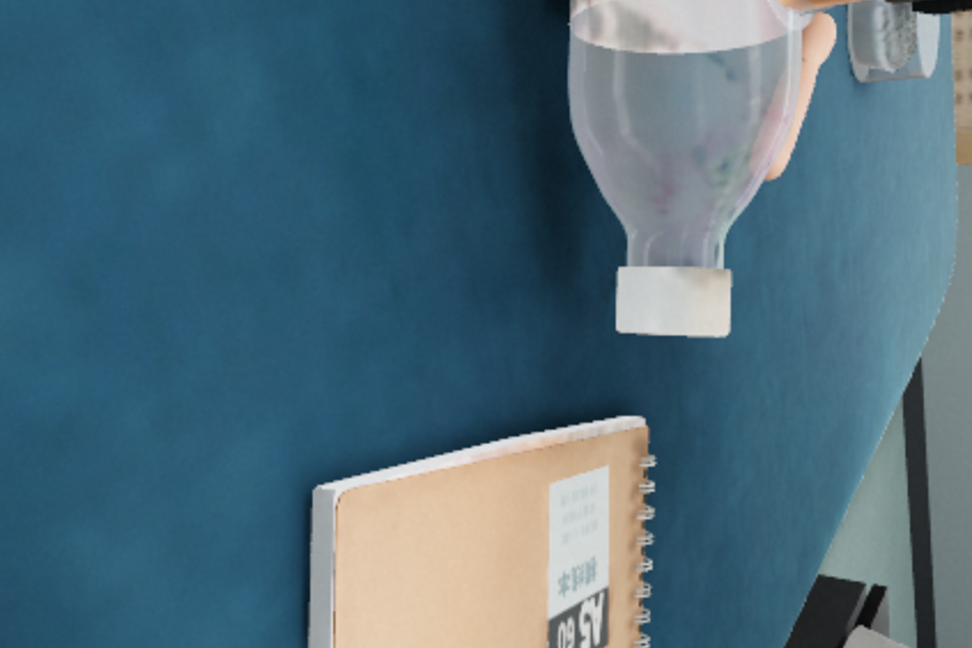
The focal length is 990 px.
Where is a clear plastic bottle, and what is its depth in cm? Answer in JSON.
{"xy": [649, 295], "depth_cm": 26.2}
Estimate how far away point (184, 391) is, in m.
0.177
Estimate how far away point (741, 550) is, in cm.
42.0
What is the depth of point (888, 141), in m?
0.614
